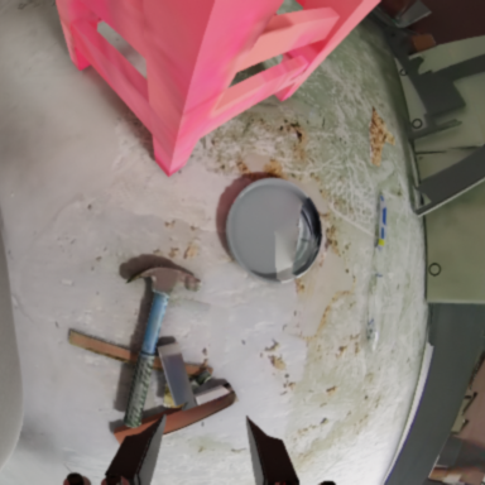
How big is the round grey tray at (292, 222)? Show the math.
Physical size ≈ 17.5 cm
Edge pixels: (238, 195), (310, 266)
Apparent size = sqrt((310 - 238)^2 + (266 - 195)^2) = 101 px
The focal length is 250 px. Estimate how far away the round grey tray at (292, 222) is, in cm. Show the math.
Depth = focal length * physical size / apparent size = 250 * 17.5 / 101 = 43.3 cm
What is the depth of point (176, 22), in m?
0.12
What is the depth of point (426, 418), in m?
0.48
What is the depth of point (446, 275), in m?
0.48
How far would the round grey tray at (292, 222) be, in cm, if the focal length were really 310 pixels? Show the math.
Depth = focal length * physical size / apparent size = 310 * 17.5 / 101 = 53.7 cm
